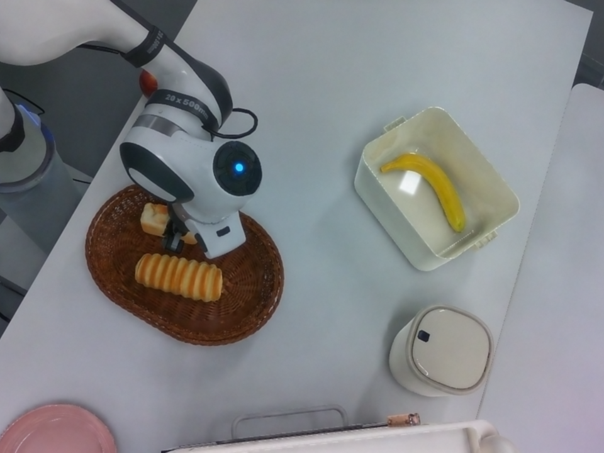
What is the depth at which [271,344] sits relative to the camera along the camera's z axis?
41.19 inches

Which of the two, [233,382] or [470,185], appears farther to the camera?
[470,185]

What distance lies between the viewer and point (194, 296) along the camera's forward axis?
1.01m

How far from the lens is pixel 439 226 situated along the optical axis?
1.16 metres

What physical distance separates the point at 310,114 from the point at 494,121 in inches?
14.99

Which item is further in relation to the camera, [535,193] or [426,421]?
[535,193]

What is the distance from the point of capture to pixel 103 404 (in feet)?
3.22

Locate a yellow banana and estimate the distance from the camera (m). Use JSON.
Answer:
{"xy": [453, 210], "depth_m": 1.135}

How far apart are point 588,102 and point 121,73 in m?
1.46

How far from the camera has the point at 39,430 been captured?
0.95 m

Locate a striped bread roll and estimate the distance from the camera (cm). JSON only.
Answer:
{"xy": [155, 272], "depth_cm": 101.2}

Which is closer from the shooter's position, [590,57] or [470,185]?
[470,185]

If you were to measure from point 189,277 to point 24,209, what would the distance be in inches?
21.66

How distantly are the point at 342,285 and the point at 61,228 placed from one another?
80.5 centimetres

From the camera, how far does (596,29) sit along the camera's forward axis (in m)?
2.06

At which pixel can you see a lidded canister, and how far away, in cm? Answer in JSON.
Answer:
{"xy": [455, 336], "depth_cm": 94.7}

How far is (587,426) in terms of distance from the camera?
1068mm

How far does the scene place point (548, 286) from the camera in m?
1.15

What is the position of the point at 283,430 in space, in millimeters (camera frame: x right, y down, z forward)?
(-31, 341, 1003)

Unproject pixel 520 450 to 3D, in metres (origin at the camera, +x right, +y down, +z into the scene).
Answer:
(0.372, 0.382, 1.040)
